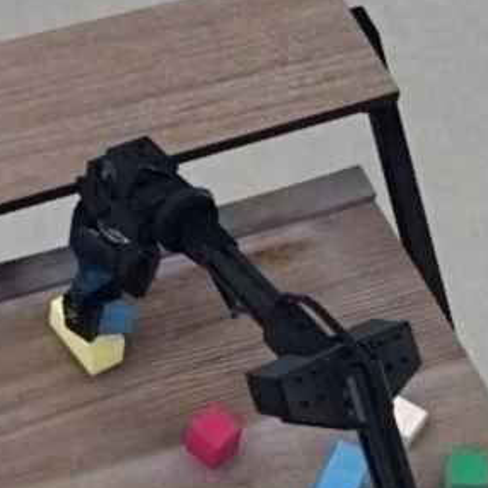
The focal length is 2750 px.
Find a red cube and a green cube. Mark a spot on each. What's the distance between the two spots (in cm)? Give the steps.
Red cube: at (217, 429), depth ≈ 206.2 cm
Green cube: at (463, 487), depth ≈ 205.4 cm
Offset in the image plane ≈ 18.8 cm
Depth offset = 206.2 - 205.4 = 0.8 cm
Total distance = sqrt(offset in the image plane^2 + depth offset^2) = sqrt(18.8^2 + 0.8^2) = 18.8 cm
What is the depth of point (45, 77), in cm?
213.9
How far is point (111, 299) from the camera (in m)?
2.04
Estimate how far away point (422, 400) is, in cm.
213.5
